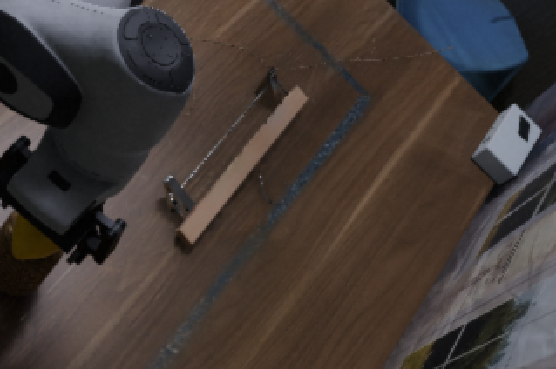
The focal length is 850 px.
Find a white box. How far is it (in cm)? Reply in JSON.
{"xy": [502, 161], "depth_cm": 144.1}
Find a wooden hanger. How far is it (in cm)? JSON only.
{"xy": [243, 169], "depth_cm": 121.3}
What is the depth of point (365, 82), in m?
1.425
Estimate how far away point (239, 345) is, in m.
1.135
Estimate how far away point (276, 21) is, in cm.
138.5
